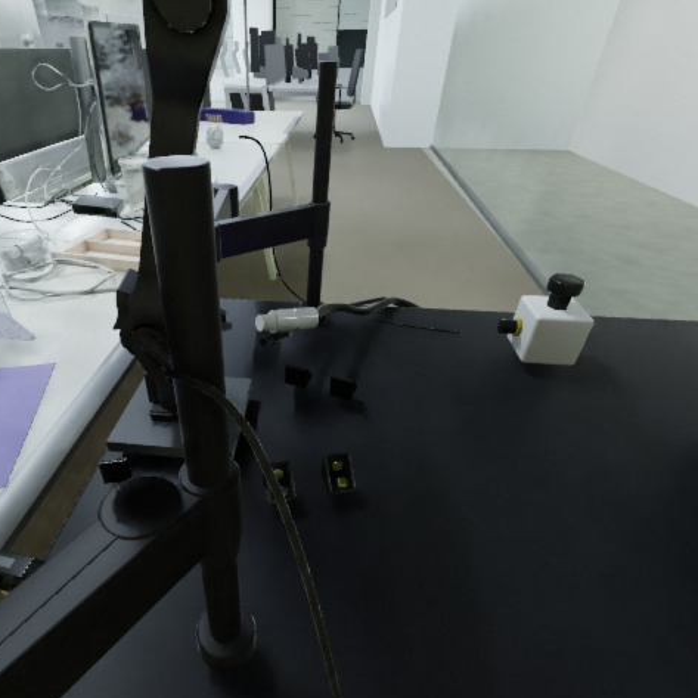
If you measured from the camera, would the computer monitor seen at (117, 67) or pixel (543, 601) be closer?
Pixel (543, 601).
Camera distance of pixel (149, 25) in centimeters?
Roughly 32.2 cm.
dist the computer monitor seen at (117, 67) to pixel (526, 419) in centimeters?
That's roughly 154.8 cm.
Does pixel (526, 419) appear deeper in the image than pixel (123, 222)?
No
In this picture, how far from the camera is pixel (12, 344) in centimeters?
I'd say 67.3 cm.
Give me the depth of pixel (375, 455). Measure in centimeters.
That's 53.6 cm.
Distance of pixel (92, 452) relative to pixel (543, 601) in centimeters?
The distance is about 147.0 cm.
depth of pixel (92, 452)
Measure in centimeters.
It's 141.4 cm away.
